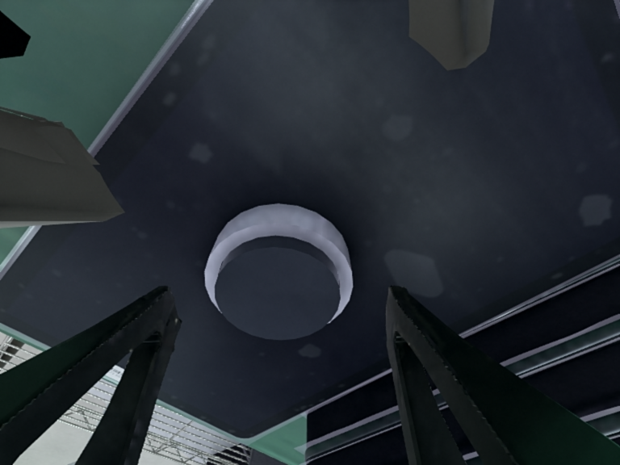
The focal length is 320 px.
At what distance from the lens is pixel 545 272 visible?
127 mm

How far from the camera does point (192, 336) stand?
0.483ft

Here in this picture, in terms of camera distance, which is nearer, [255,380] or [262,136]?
[262,136]

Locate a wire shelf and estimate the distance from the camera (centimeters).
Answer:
[159, 449], 57.6 centimeters

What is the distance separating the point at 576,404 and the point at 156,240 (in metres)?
0.183

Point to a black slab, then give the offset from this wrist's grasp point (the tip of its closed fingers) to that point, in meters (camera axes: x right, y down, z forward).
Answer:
[560,348], offset (0.125, 0.031, 0.042)

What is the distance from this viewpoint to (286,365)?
0.159m

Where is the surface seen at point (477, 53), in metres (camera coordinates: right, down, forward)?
(0.008, -0.008, 0.014)

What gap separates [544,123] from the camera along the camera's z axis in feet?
0.315

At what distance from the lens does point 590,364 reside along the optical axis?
0.140 meters

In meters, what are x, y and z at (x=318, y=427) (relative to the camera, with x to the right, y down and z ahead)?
(0.006, 0.129, 0.213)

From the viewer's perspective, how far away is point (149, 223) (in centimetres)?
11.5

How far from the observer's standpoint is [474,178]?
0.105 m

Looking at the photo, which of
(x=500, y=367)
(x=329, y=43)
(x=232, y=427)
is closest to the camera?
(x=500, y=367)

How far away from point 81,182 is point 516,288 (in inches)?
6.00

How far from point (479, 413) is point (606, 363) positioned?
0.134 metres

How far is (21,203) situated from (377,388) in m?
0.219

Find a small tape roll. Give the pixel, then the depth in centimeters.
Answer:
[261,288], 10.5 centimeters

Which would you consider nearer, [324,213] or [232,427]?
[324,213]

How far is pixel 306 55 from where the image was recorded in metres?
0.086
